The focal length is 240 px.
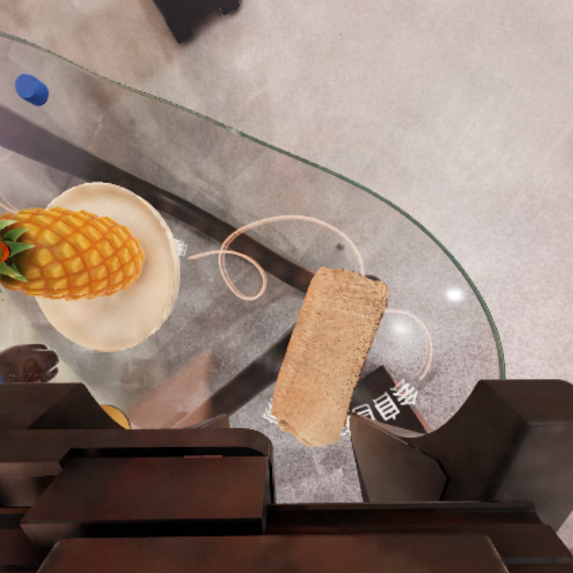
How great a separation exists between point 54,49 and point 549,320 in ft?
5.008

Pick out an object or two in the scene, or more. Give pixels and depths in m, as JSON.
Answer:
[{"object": "brown rounded block", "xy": [300, 388], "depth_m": 0.238}, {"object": "yellow pineapple", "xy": [52, 268], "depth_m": 0.206}, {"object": "blue bottle cap", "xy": [30, 83], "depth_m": 0.301}]

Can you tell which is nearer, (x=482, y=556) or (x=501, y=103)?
(x=482, y=556)

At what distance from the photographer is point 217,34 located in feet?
2.123

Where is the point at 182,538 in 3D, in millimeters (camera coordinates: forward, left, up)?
(27, 11, -28)

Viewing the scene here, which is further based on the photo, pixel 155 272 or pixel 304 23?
pixel 304 23

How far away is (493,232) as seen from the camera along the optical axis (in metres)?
0.590

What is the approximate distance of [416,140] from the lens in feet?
1.965

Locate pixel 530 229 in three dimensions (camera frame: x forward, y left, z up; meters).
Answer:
(0.578, -0.613, 0.143)

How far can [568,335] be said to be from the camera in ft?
1.919

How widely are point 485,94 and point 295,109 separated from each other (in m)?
0.463

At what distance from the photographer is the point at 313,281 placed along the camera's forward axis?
0.800 ft

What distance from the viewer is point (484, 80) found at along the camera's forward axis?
56.6 centimetres

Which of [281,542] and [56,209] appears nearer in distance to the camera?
[281,542]

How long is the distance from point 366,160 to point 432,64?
0.269 meters

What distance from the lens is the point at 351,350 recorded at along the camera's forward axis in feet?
0.755

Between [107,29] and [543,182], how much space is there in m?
1.211

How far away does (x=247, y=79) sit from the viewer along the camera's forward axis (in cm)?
64.6
